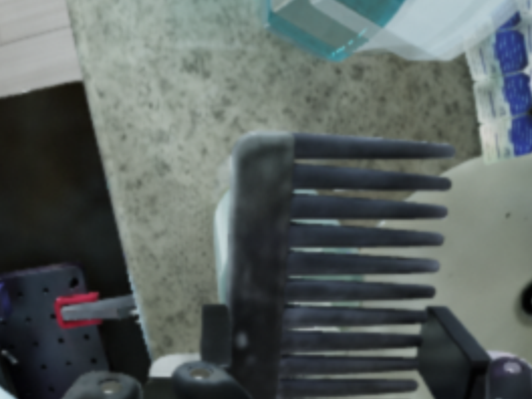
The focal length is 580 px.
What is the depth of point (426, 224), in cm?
51.0
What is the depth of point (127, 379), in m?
0.116
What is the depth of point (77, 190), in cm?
47.1
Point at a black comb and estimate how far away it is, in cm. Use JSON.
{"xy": [254, 325], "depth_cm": 16.0}
